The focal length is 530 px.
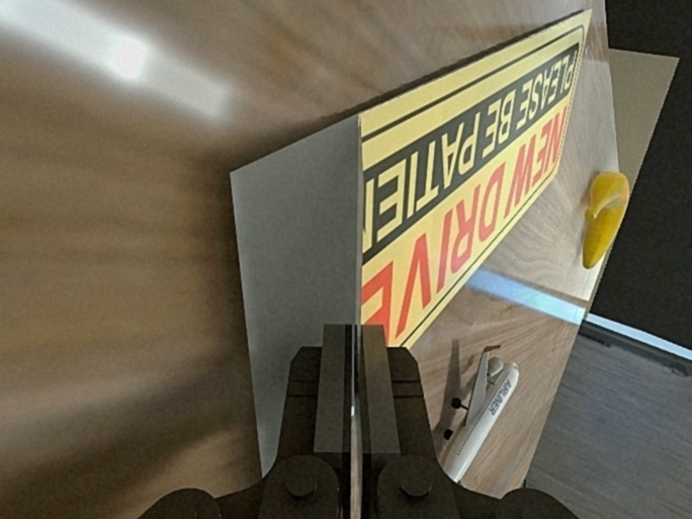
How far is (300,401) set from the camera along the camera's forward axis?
0.111 m

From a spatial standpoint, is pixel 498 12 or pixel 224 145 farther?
pixel 498 12

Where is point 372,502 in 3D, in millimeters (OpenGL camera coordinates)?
(5, -41, -95)

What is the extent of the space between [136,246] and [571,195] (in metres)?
0.436

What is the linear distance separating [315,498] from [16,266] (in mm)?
56

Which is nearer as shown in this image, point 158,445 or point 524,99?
point 158,445

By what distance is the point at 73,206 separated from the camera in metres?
0.074

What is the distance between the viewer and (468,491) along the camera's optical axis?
94 millimetres

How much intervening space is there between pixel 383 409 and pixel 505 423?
50.7 cm

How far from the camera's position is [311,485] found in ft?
0.288

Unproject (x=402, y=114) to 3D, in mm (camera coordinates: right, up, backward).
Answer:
(15, 38, -137)

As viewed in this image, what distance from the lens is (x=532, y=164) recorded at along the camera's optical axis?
0.271m

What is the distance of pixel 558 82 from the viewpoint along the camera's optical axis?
0.873 ft

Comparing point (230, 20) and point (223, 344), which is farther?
point (223, 344)

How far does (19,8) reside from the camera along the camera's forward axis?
0.059m

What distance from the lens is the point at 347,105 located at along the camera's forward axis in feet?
0.399

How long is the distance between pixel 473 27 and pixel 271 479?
145mm
